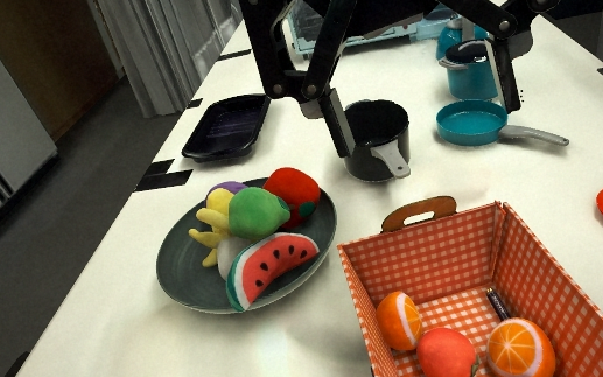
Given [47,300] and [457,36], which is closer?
[457,36]

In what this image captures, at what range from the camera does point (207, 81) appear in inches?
49.07

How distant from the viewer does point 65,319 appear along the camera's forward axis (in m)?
0.619

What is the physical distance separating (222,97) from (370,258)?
2.545 feet

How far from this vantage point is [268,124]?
93.8 centimetres

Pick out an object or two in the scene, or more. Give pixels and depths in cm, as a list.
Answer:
- green plush toy (249,209): 52.5 cm
- toy orange (531,367): 36.8 cm
- teal toy frying pan (483,124): 73.5 cm
- watermelon slice plush toy (292,250): 54.6 cm
- black tray (224,133): 94.3 cm
- red plush fruit (448,351): 38.7 cm

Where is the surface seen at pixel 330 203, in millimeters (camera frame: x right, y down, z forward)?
(41, 20, 618)

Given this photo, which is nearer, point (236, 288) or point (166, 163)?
point (236, 288)

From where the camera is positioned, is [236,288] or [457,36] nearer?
[236,288]

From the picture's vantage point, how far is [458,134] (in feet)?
2.266

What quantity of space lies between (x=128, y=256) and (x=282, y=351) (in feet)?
1.061

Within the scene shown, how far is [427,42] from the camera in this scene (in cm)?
109.4

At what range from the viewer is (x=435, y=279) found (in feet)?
1.559

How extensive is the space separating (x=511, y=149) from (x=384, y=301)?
373 mm

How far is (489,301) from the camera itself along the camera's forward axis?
0.464 m

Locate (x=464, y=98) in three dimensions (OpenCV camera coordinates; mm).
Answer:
(306, -169, 806)

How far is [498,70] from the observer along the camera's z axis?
0.212m

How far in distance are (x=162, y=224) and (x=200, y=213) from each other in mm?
210
